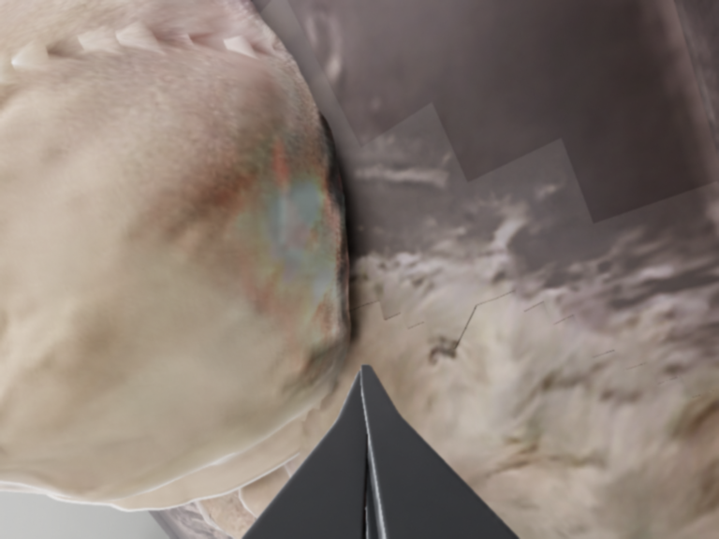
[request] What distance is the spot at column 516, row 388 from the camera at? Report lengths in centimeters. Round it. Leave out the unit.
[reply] 12
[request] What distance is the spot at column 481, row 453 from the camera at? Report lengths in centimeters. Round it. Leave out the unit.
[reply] 13
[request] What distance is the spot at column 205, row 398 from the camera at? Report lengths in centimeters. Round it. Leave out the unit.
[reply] 10
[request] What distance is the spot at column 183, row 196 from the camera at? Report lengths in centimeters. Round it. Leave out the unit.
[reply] 8
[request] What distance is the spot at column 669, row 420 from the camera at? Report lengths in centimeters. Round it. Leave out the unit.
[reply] 12
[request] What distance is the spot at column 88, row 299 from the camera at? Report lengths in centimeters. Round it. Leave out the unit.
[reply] 7
